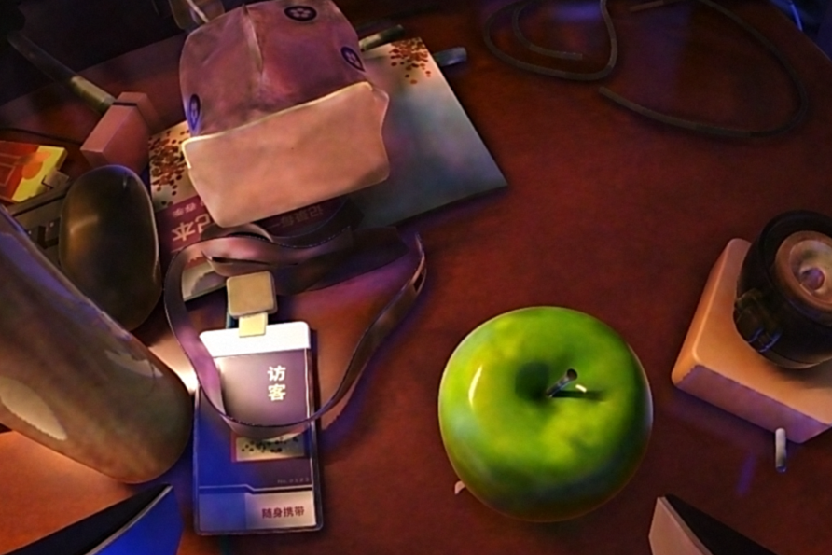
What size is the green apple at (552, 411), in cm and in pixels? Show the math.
True size ≈ 7.4 cm
Opposite edges: (441, 434), (651, 392)
Size in the image = √((651 - 441)² + (434 - 392)²) = 214 px
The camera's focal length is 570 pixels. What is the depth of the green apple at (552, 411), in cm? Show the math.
Depth = focal length × true size / size in the image = 570 × 7.4 / 214 = 19.7 cm
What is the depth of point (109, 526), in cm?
6.6
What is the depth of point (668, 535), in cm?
7.8
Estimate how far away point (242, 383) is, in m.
0.25
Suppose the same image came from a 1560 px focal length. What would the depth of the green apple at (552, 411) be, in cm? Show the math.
Depth = focal length × true size / size in the image = 1560 × 7.4 / 214 = 53.9 cm
